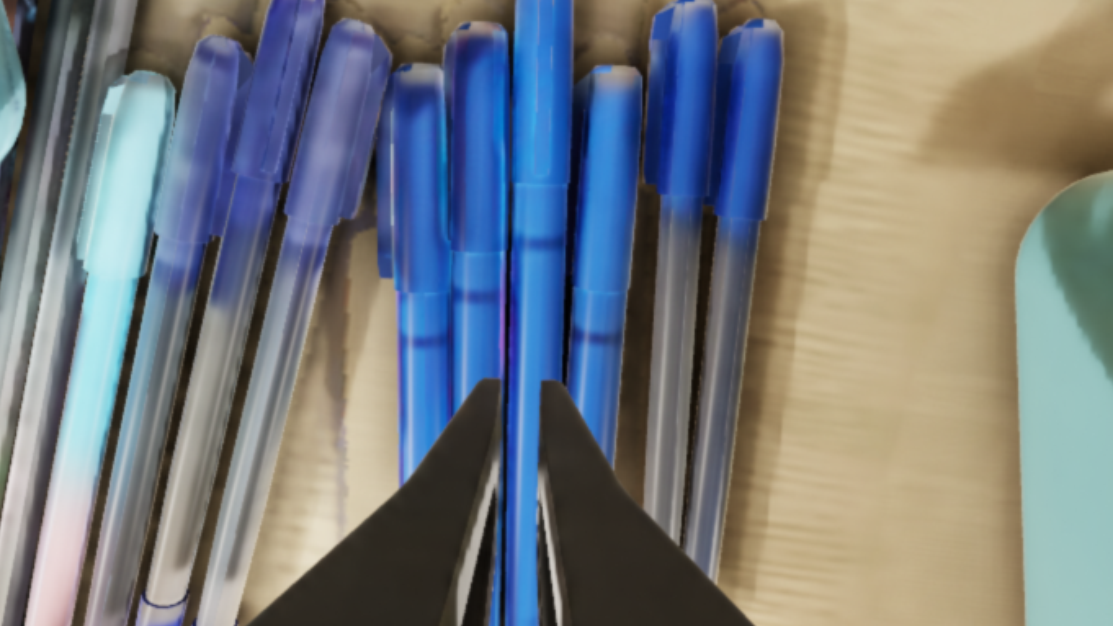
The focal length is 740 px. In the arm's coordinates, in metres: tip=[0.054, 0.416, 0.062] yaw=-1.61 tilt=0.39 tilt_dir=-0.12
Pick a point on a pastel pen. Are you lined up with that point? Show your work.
Pastel pen: at (102, 370)
Where the gripper would land: (517, 333)
Error right in the image ≈ -0.086 m
Error up in the image ≈ -0.009 m
Image right, in the arm's axes = (cos(yaw), sin(yaw)) = (cos(-1.61), sin(-1.61)) = (-0.039, -0.999)
Image up, in the arm's axes = (-sin(yaw), cos(yaw)) = (0.999, -0.039)
Move = error right × image right + error up × image up = -0.086 × (-0.039, -0.999) + (-0.009) × (0.999, -0.039) = (-0.006, 0.086) m
Target = tip + move = (0.054, 0.416) + (-0.006, 0.086) = (0.048, 0.502) m
Length of the move = √((-0.006)² + 0.086²) = 0.086 m
Lined up (within 0.02 m)? 0.086 ≥ 0.02, so no
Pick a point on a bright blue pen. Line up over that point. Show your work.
Bright blue pen: at (429, 257)
Where the gripper would land: (517, 333)
Error right in the image ≈ -0.019 m
Error up in the image ≈ 0.016 m
Image right, in the arm's axes = (cos(yaw), sin(yaw)) = (cos(-1.61), sin(-1.61)) = (-0.039, -0.999)
Image up, in the arm's axes = (-sin(yaw), cos(yaw)) = (0.999, -0.039)
Move = error right × image right + error up × image up = -0.019 × (-0.039, -0.999) + 0.016 × (0.999, -0.039) = (0.017, 0.018) m
Target = tip + move = (0.054, 0.416) + (0.017, 0.018) = (0.071, 0.434) m
Length of the move = √(0.017² + 0.018²) = 0.025 m
Lined up already (within 0.02 m)? 0.025 ≥ 0.02, so no
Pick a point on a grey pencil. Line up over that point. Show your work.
Grey pencil: at (108, 23)
Where the gripper would land: (517, 333)
Error right in the image ≈ -0.082 m
Error up in the image ≈ 0.061 m
Image right, in the arm's axes = (cos(yaw), sin(yaw)) = (cos(-1.61), sin(-1.61)) = (-0.039, -0.999)
Image up, in the arm's axes = (-sin(yaw), cos(yaw)) = (0.999, -0.039)
Move = error right × image right + error up × image up = -0.082 × (-0.039, -0.999) + 0.061 × (0.999, -0.039) = (0.064, 0.080) m
Target = tip + move = (0.054, 0.416) + (0.064, 0.080) = (0.118, 0.496) m
Length of the move = √(0.064² + 0.080²) = 0.102 m
Lined up already (within 0.02 m)? 0.102 ≥ 0.02, so no
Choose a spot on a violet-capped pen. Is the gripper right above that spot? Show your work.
Violet-capped pen: at (249, 196)
Where the gripper would land: (517, 333)
Error right in the image ≈ -0.055 m
Error up in the image ≈ 0.027 m
Image right, in the arm's axes = (cos(yaw), sin(yaw)) = (cos(-1.61), sin(-1.61)) = (-0.039, -0.999)
Image up, in the arm's axes = (-sin(yaw), cos(yaw)) = (0.999, -0.039)
Move = error right × image right + error up × image up = -0.055 × (-0.039, -0.999) + 0.027 × (0.999, -0.039) = (0.029, 0.054) m
Target = tip + move = (0.054, 0.416) + (0.029, 0.054) = (0.083, 0.470) m
Length of the move = √(0.029² + 0.054²) = 0.061 m
Lined up (within 0.02 m)? 0.061 ≥ 0.02, so no
